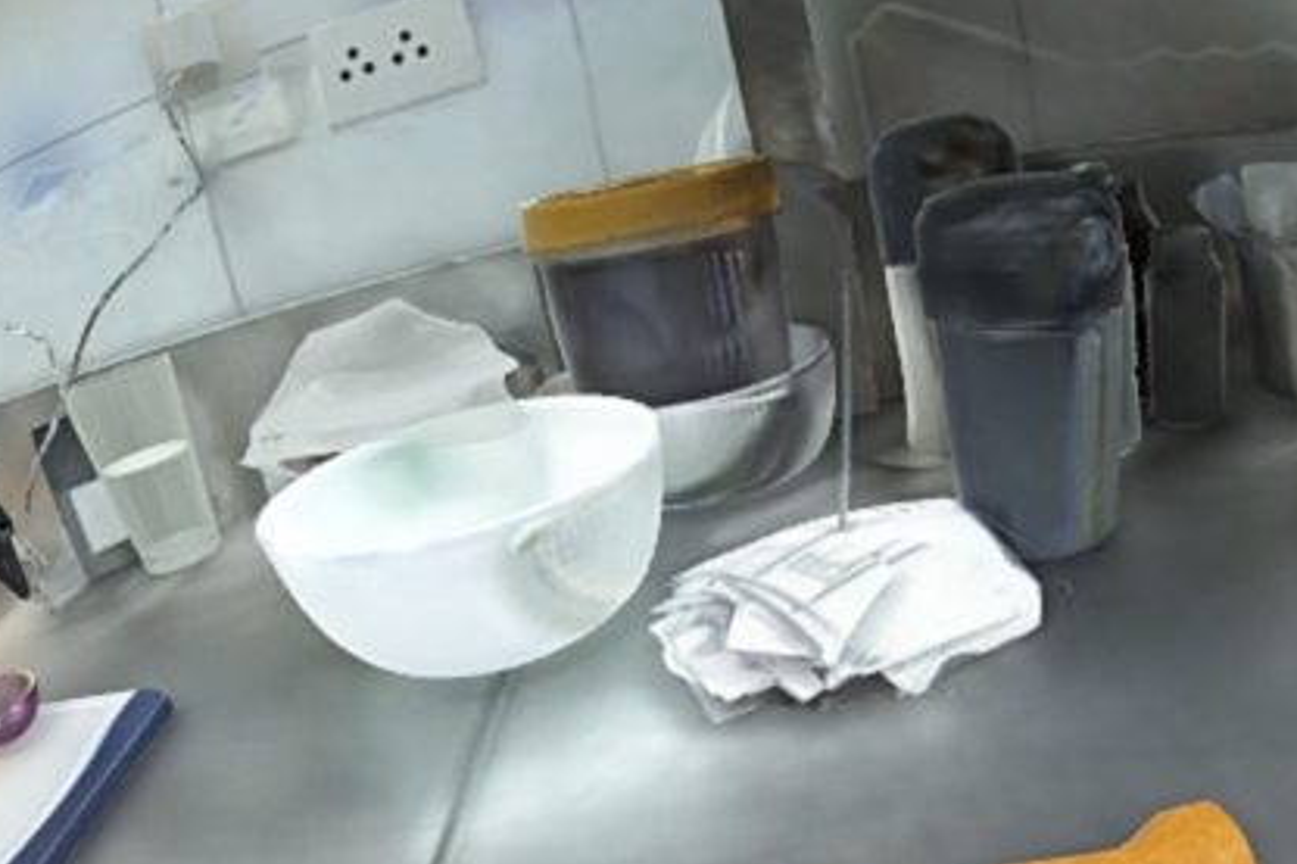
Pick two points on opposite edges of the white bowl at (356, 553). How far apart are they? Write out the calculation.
Real size ~ 15.6 cm
Opposite edges: (293, 598), (660, 491)
Apparent size = sqrt((660 - 293)**2 + (598 - 491)**2) = 382 px
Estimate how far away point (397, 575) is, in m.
0.35
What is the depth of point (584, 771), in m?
0.33
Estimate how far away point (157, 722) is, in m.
0.42
